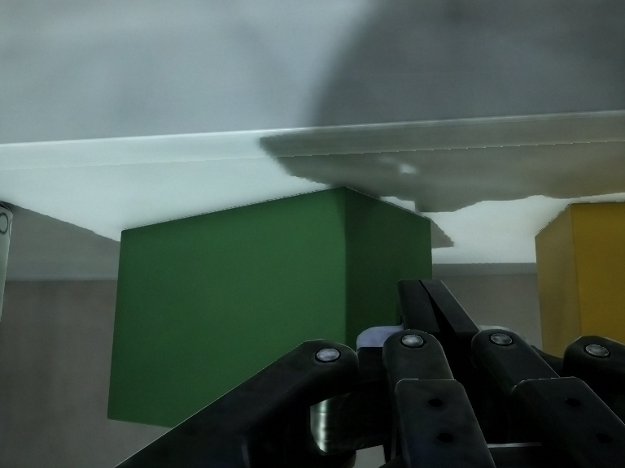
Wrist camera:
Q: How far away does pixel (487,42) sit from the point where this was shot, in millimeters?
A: 131 mm
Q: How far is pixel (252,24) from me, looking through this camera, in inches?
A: 5.6 in
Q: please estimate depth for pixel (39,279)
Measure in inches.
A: 17.4 in
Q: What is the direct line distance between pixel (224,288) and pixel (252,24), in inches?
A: 3.8 in
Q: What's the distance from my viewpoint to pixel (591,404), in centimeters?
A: 9.4 cm
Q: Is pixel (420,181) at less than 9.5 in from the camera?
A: yes
